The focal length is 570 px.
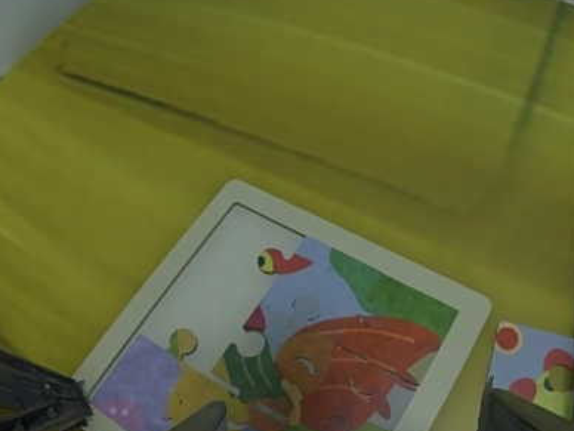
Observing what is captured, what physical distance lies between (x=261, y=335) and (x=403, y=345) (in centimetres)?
4.6

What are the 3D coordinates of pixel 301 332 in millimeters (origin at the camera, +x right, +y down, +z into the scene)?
(4, 37, 181)

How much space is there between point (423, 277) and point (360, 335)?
0.098ft

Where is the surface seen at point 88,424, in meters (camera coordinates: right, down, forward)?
(-0.066, 0.067, 0.171)

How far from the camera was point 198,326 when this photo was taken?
189 mm

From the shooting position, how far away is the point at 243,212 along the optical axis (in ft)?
0.700

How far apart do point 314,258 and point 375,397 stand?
53mm

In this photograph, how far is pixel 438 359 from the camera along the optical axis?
0.170 metres

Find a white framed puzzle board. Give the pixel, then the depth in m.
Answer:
(225, 279), 0.198 m

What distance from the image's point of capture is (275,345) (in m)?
0.179

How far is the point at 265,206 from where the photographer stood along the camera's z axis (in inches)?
8.30

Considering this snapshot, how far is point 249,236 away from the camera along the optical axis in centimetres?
20.7

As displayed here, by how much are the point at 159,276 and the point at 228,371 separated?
4.5 cm

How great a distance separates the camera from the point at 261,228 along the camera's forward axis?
208mm

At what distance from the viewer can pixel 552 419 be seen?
0.076m
